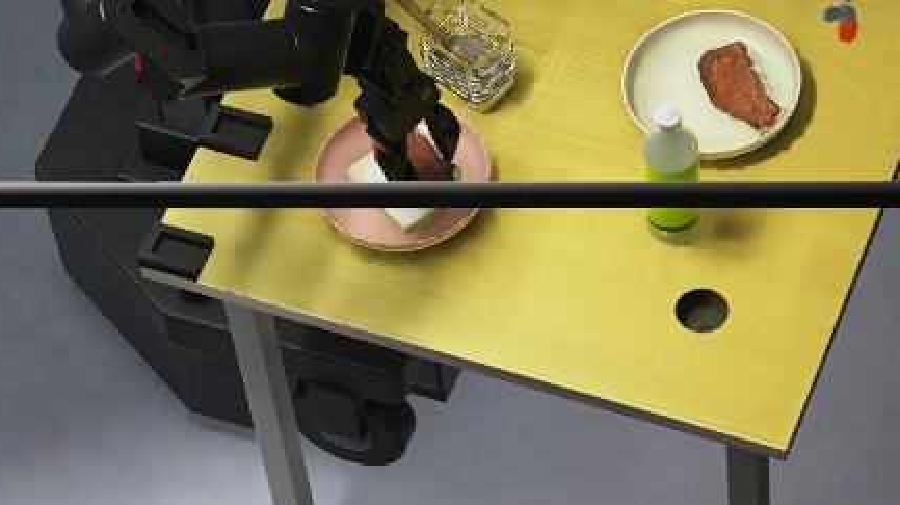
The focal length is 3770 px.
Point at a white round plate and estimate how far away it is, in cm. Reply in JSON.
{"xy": [676, 48], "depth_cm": 451.3}
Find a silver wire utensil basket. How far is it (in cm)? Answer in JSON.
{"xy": [460, 88], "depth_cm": 447.9}
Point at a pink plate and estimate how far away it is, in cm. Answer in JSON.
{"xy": [379, 231], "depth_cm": 443.0}
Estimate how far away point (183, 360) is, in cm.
507.0
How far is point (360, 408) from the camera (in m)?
4.982
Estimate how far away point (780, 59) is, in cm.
447.8
